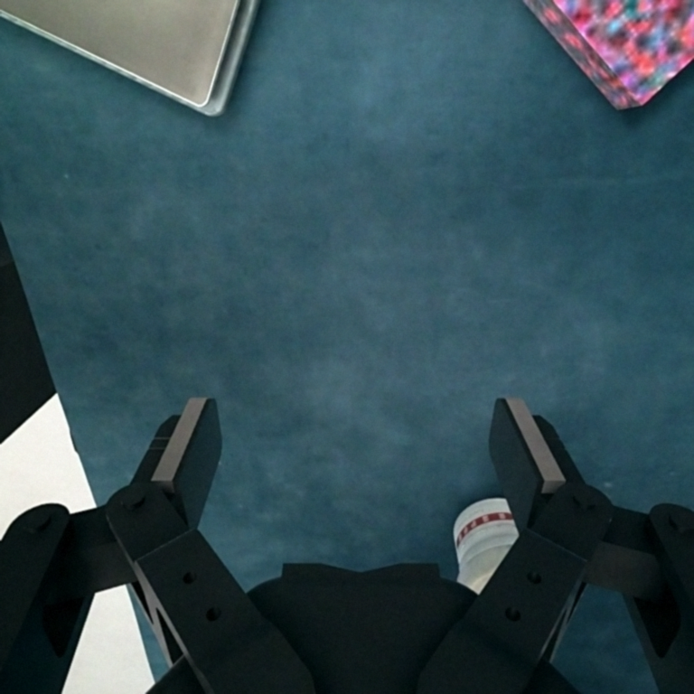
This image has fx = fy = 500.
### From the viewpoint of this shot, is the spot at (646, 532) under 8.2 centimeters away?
No.

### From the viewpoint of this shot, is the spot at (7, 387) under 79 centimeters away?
Yes.

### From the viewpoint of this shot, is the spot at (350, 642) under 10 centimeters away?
Yes.

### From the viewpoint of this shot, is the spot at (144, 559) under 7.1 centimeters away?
No.

